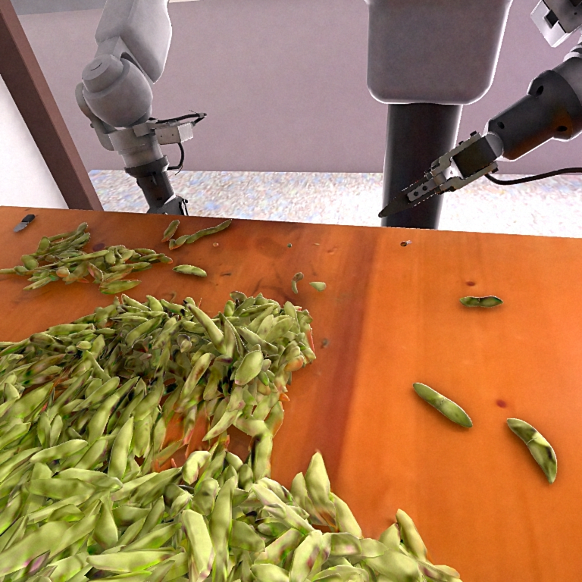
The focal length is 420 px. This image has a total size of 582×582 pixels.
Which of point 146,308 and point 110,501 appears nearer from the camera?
point 110,501

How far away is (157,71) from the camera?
69.3 cm

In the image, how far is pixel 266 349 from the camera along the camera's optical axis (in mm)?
367

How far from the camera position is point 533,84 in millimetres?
397

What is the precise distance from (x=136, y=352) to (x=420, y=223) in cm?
66.1

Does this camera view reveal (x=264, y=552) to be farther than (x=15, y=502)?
No

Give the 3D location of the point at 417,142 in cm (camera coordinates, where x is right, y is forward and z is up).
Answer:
(22.6, 74.8, 26.4)

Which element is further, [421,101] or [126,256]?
[421,101]

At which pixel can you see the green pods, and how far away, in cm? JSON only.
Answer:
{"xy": [107, 274], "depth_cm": 48.3}

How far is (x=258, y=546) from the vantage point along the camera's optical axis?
0.731ft

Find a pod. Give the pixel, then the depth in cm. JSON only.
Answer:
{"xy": [111, 386], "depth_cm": 34.7}

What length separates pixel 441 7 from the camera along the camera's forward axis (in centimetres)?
59.5

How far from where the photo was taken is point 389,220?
886 mm

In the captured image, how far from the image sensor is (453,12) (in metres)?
0.60

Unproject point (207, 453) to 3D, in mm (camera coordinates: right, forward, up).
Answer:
(-61, 305, -118)

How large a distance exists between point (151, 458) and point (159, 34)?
0.69 metres

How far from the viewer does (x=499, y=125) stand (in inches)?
15.90

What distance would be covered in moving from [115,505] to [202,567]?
100 millimetres

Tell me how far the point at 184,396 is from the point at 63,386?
0.11 m
